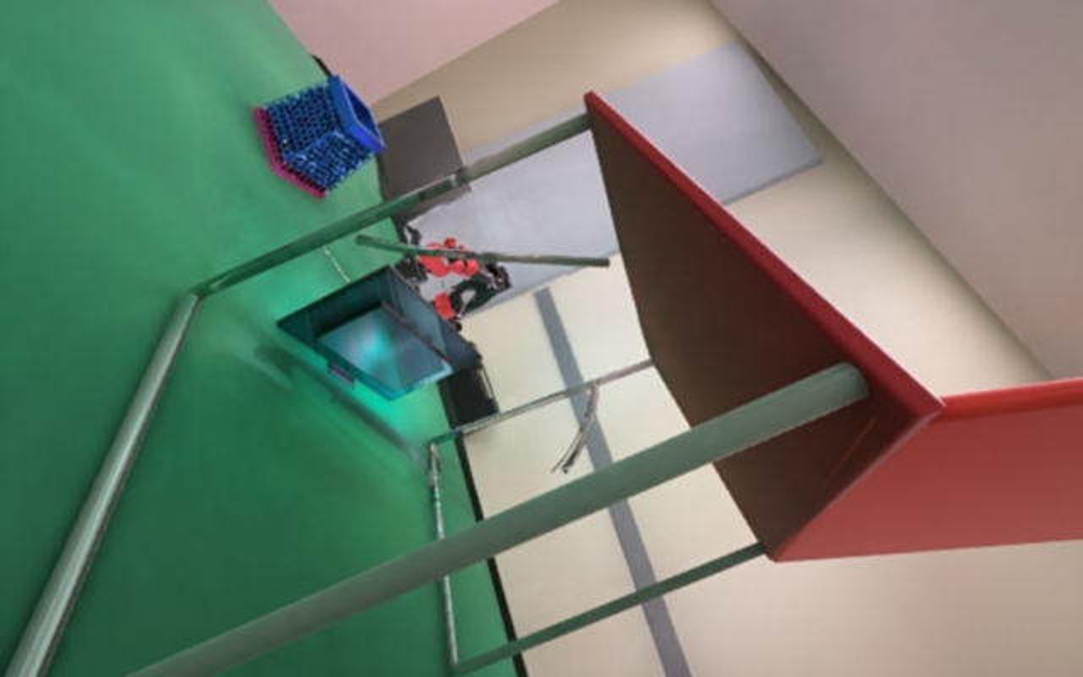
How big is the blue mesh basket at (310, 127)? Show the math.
True size ≈ 20.4 cm
Opposite edges: (269, 161), (373, 119)
Size in pixels = sqrt((373 - 269)^2 + (161 - 119)^2) = 112 px
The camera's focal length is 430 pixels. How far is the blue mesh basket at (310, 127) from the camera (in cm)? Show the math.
Distance from the camera = focal length * true size / size in pixels = 430 * 20.4 / 112 = 78.3 cm
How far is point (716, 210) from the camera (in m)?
0.24
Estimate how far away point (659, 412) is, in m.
1.94
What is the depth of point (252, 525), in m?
0.41
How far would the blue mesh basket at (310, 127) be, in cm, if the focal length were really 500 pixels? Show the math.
Distance from the camera = focal length * true size / size in pixels = 500 * 20.4 / 112 = 91.1 cm
